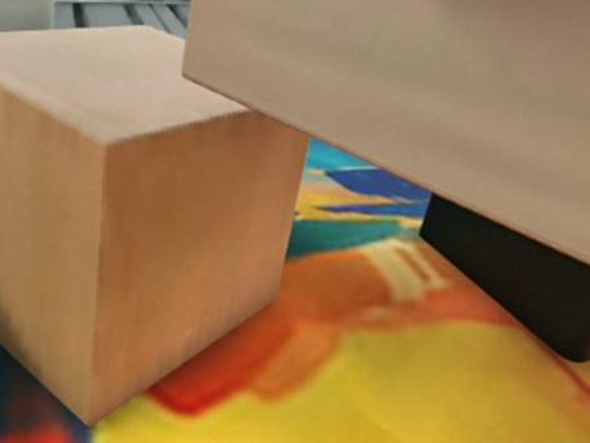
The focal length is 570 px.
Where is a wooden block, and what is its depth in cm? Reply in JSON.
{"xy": [62, 248], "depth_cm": 9.7}
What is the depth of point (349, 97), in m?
0.057
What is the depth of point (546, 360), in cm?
15.0
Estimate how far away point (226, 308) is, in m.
0.131
